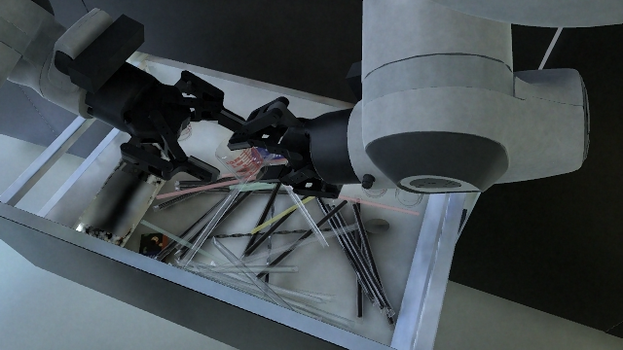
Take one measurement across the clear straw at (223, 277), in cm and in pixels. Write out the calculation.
Actual size ≈ 10.0 cm
Edges: (193, 267), (263, 292)
Apparent size = √((263 − 193)² + (292 − 267)²) = 74 px
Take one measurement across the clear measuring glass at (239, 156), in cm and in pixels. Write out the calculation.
Actual size ≈ 6.5 cm
Edges: (223, 140), (261, 177)
Apparent size = √((261 − 223)² + (177 − 140)²) = 53 px
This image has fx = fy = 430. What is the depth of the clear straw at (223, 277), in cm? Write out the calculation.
Distance = focal length × actual size ÷ apparent size = 430 × 10.0 ÷ 74 = 58.1 cm
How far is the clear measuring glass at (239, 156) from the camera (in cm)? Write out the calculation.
Distance = focal length × actual size ÷ apparent size = 430 × 6.5 ÷ 53 = 52.7 cm
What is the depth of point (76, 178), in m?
0.65
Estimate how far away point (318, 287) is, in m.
0.59
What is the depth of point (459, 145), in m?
0.24
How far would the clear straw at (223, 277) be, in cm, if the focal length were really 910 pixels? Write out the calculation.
Distance = focal length × actual size ÷ apparent size = 910 × 10.0 ÷ 74 = 123.0 cm
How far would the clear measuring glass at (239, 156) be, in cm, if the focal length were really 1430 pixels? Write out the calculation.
Distance = focal length × actual size ÷ apparent size = 1430 × 6.5 ÷ 53 = 175.4 cm
